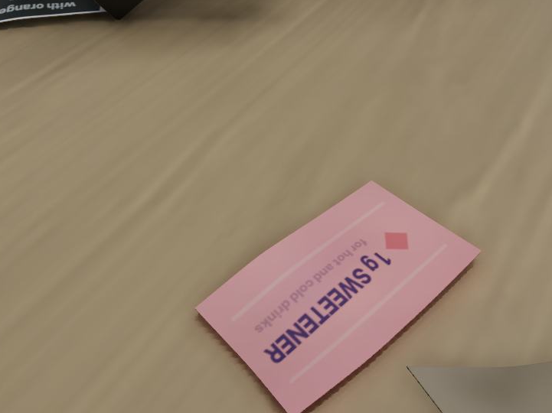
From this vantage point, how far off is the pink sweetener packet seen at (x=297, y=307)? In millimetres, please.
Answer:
116 millimeters
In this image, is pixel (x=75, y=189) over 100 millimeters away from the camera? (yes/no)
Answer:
yes
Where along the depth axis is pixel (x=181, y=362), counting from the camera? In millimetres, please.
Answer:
112 millimeters
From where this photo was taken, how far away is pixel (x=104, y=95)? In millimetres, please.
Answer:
182 millimeters
